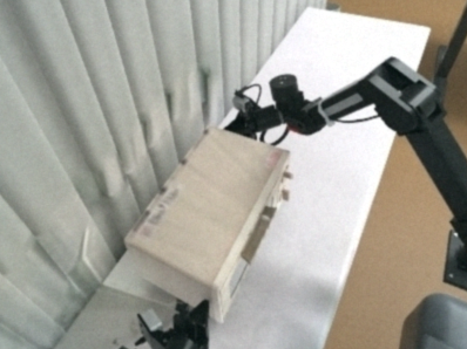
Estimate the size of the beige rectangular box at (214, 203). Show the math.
True size ≈ 38.1 cm
Edges: (167, 292), (249, 138)
Size in the image = √((249 − 167)² + (292 − 138)²) = 174 px
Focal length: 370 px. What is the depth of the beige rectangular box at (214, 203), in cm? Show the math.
Depth = focal length × true size ÷ size in the image = 370 × 38.1 ÷ 174 = 81.0 cm
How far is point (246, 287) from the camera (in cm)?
84.1
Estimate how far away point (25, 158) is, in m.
0.575
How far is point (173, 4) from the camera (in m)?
0.778
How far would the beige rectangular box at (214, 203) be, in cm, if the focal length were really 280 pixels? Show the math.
Depth = focal length × true size ÷ size in the image = 280 × 38.1 ÷ 174 = 61.3 cm
